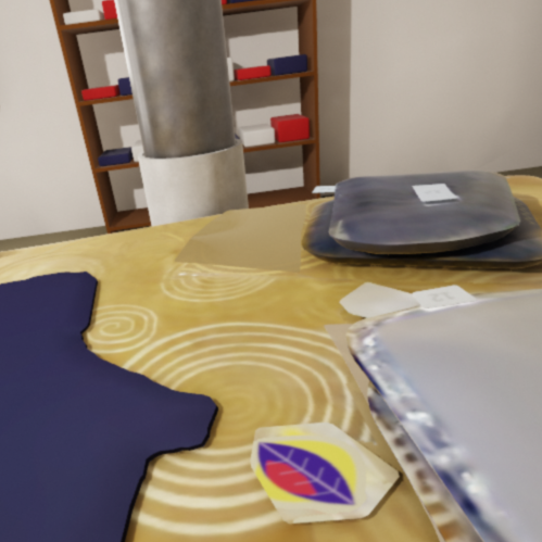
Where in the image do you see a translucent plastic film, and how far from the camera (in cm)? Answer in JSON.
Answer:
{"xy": [254, 249], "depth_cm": 46.0}

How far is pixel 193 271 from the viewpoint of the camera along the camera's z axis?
44.6 centimetres

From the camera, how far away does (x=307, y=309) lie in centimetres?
36.3

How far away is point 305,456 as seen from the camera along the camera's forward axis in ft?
0.736

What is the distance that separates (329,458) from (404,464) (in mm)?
36

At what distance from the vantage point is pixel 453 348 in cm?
24.9

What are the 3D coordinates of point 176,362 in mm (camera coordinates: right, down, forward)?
(-70, 66, 306)

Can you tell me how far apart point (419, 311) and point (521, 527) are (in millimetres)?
149

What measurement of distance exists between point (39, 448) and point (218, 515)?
0.109 meters

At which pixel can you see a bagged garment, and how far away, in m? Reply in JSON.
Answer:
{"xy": [464, 210], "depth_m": 0.413}

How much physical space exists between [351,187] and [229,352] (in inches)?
11.17

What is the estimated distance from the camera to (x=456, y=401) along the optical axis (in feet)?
0.696

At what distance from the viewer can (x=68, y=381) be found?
28.0 cm

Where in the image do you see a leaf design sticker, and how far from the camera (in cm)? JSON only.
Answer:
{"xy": [317, 463], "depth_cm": 22.0}

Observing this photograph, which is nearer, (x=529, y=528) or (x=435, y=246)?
(x=529, y=528)

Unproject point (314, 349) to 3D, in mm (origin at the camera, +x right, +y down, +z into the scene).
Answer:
(27, 56, 312)

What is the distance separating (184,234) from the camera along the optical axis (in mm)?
549

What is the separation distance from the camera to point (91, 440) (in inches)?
9.13
